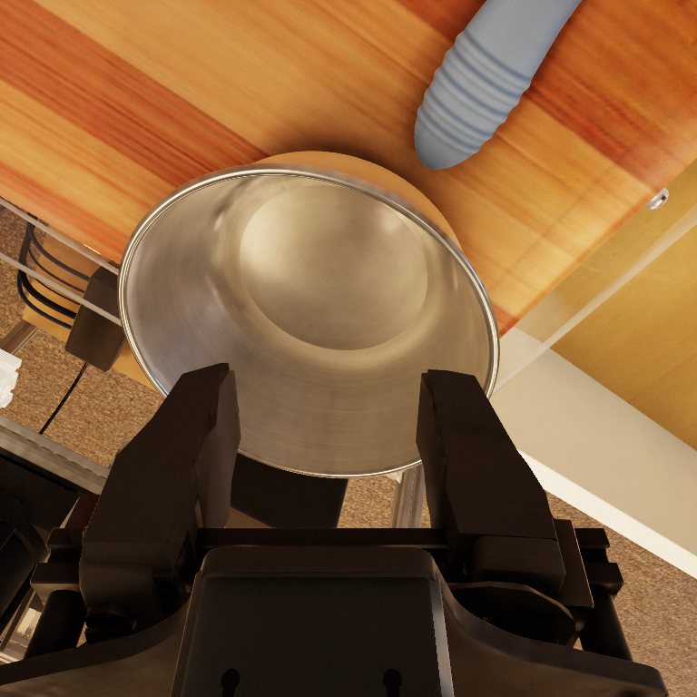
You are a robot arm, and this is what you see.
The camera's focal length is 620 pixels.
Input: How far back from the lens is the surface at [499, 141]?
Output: 18.1 centimetres
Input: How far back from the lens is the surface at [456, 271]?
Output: 20.4 centimetres
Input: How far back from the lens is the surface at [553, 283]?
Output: 20.7 centimetres
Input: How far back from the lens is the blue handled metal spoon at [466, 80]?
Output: 16.0 centimetres
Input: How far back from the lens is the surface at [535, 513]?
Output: 10.2 centimetres
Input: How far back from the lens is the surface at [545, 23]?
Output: 15.2 centimetres
